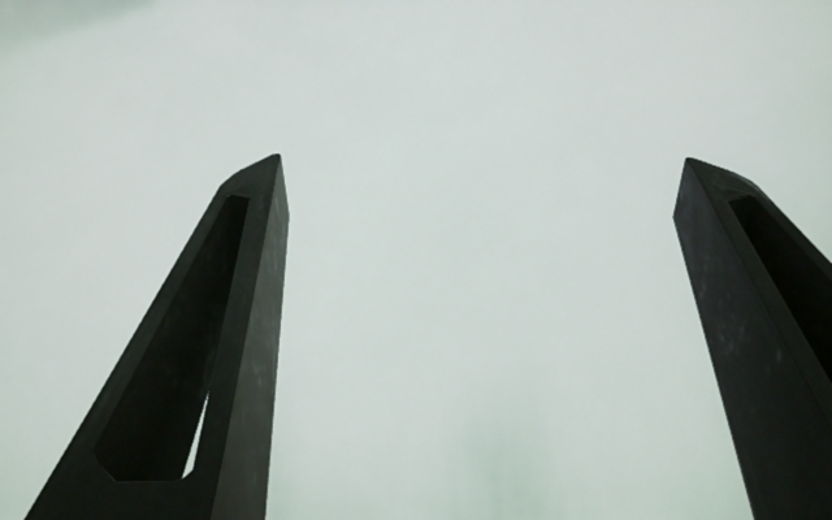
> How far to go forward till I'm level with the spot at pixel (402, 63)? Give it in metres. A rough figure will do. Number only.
0.16
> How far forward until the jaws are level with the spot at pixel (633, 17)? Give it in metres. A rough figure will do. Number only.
0.15
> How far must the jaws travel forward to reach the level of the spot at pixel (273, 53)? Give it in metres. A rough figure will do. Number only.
0.19
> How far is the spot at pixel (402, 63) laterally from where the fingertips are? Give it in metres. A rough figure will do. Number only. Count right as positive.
-0.01
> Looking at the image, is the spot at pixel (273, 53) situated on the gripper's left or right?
left
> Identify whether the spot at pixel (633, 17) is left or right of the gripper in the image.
right
